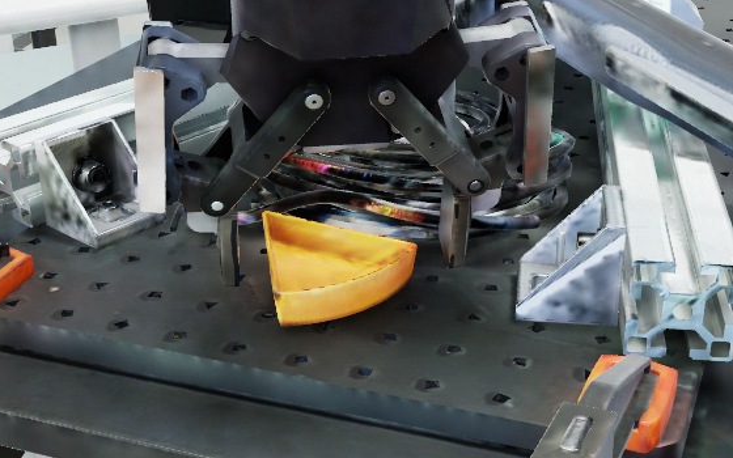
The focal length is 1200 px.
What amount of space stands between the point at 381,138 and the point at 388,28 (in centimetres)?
6.6

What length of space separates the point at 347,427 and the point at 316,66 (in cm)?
12.6

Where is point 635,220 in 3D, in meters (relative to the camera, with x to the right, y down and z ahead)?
(0.101, -0.003, 0.448)

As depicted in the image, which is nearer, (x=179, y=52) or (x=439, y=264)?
(x=179, y=52)

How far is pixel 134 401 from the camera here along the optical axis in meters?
0.438

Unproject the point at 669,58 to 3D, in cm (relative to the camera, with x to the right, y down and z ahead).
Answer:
(12.8, -7.2, 50.7)

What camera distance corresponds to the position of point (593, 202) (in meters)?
0.475

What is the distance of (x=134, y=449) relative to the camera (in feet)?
1.367

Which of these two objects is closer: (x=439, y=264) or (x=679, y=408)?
(x=679, y=408)

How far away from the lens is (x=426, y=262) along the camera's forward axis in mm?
508

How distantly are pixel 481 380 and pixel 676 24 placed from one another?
0.196 meters

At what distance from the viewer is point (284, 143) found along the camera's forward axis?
413 millimetres

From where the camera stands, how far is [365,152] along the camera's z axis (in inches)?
20.53

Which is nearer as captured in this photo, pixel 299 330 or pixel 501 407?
pixel 501 407

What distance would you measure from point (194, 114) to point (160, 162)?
187mm

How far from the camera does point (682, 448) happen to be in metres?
0.397

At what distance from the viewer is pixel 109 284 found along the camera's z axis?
0.495 metres
